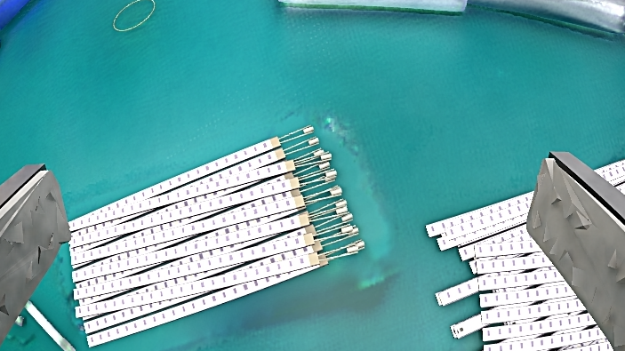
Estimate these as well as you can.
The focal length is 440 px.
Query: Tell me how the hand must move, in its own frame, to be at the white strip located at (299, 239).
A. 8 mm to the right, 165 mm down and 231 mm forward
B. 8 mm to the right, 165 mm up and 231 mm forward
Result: A.
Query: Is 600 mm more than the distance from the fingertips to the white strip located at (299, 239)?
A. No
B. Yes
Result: B.
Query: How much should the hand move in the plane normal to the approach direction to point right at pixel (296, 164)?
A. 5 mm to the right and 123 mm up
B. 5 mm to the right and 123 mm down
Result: B.
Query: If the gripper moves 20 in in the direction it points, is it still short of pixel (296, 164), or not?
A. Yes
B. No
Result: B.
